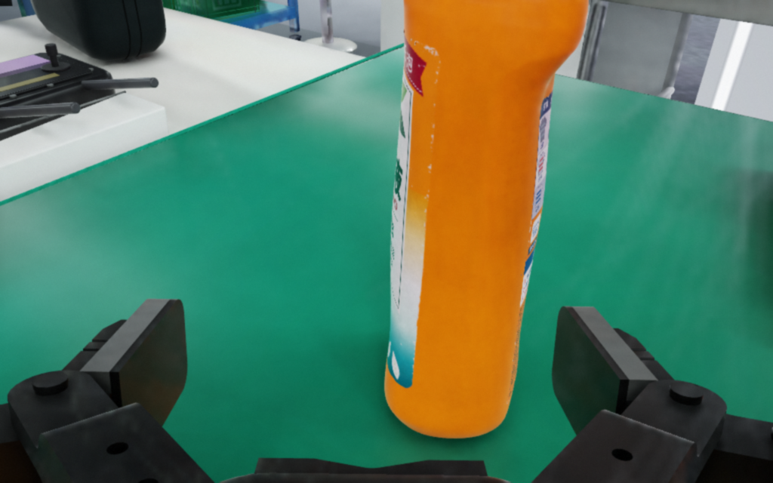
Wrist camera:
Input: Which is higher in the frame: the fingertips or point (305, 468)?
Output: the fingertips
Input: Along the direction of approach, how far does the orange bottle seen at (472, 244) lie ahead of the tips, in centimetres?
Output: 11.4 centimetres
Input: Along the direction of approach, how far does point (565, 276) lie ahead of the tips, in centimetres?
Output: 30.5 centimetres
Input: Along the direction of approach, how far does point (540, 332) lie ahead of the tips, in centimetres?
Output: 24.4 centimetres
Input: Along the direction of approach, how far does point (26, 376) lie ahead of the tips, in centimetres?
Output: 19.9 centimetres
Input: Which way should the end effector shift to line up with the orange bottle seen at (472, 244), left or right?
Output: right
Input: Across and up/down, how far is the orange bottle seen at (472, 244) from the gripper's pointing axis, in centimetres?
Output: right: 4.1 centimetres, down: 1.2 centimetres
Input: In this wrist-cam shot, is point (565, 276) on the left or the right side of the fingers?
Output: right
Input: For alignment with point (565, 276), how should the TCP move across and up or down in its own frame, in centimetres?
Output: right: 14.2 centimetres, down: 9.5 centimetres
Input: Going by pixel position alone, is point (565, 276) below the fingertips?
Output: no
